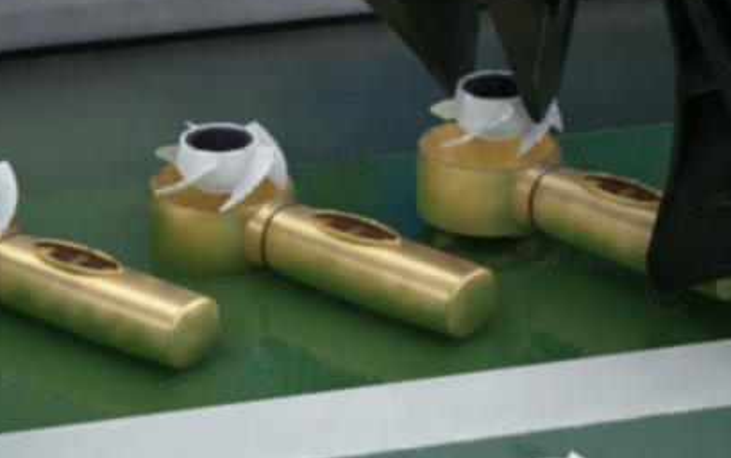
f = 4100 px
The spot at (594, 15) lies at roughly 1.53 m from the camera.
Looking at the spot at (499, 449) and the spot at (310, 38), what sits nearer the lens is the spot at (499, 449).
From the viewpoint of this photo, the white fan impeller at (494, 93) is 1.33 m away.
